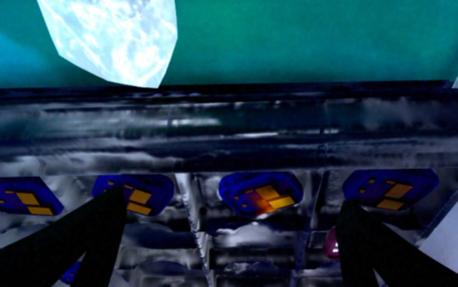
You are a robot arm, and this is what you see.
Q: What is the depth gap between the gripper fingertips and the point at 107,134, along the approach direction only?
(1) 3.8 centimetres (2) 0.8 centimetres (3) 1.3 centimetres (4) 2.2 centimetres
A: 1
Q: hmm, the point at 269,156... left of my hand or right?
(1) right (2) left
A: 1
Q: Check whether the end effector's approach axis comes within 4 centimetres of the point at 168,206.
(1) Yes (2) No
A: 2
